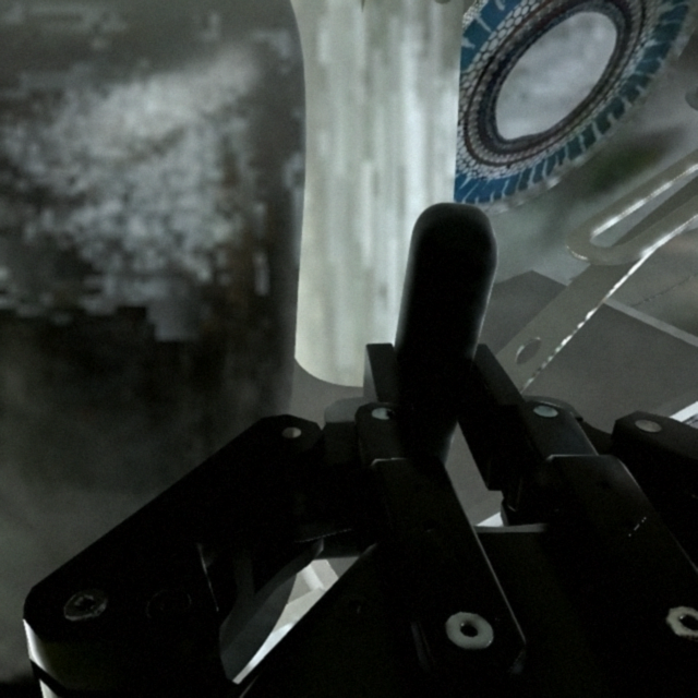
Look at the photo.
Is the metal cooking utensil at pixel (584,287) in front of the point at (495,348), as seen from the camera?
yes
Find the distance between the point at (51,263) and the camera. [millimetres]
78 mm
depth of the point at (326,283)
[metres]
0.421 m
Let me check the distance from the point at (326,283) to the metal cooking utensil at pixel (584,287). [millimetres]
193 mm
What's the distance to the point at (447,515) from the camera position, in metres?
0.088 m
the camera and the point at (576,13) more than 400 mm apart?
yes
